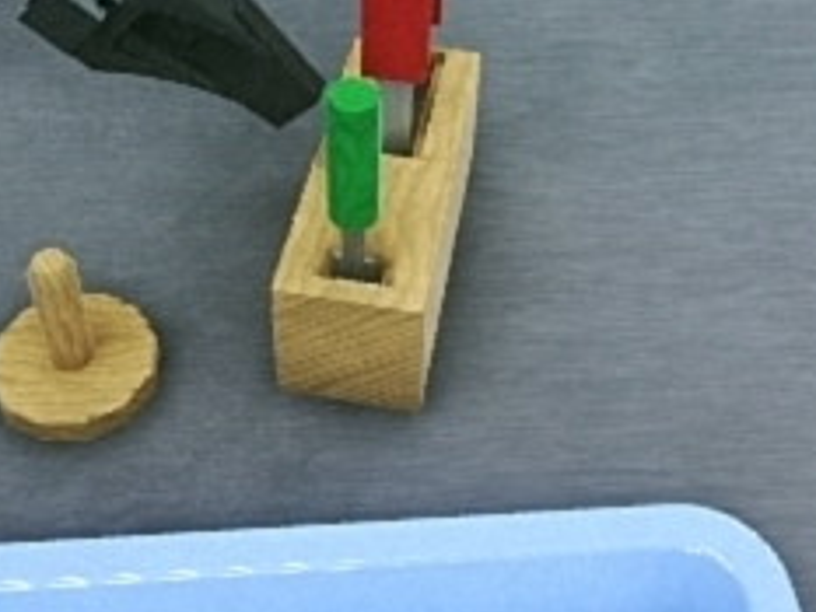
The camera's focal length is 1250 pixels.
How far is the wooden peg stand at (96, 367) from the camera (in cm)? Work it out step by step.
True size ≈ 5.9 cm
Edges: (10, 325), (150, 394)
Apparent size = √((150 - 10)² + (394 - 325)²) = 156 px
Depth = focal length · true size / apparent size = 1250 · 5.9 / 156 = 47.3 cm
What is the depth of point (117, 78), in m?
0.577
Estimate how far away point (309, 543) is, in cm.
36.9
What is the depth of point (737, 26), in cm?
60.7
